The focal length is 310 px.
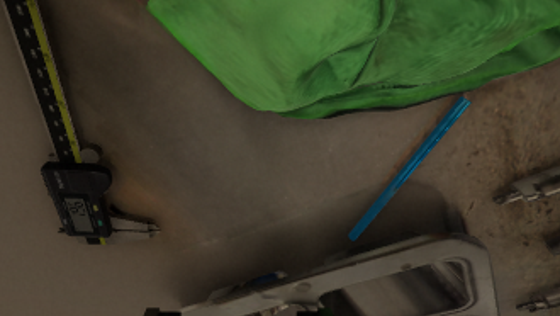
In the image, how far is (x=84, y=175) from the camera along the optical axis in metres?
0.171

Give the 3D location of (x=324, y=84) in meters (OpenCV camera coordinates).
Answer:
(0.019, -0.033, 0.139)

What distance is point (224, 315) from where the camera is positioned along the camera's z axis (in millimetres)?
229

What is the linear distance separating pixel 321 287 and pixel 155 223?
0.402 ft

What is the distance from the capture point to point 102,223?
7.72 inches

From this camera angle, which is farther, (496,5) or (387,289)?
(387,289)

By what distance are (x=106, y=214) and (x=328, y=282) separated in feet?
0.504

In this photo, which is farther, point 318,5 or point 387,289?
point 387,289

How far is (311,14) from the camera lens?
0.341ft

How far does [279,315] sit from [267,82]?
229 millimetres

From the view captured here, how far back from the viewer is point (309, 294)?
0.220m

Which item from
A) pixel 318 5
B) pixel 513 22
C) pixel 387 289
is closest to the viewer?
pixel 318 5

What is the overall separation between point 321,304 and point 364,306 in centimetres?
4.5

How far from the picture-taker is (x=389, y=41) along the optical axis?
0.467 feet

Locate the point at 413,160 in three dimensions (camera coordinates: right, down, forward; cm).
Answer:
(7.9, 0.0, 19.8)

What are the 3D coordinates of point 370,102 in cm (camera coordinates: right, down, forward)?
(4.7, -3.0, 17.1)

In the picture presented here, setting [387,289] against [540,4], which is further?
[387,289]

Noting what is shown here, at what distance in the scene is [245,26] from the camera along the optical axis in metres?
0.125

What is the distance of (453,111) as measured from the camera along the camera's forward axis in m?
0.179

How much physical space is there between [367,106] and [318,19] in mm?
78

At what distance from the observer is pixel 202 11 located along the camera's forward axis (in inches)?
5.19

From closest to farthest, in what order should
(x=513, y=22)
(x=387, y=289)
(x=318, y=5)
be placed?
(x=318, y=5), (x=513, y=22), (x=387, y=289)

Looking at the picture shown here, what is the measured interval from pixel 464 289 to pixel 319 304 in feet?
0.320
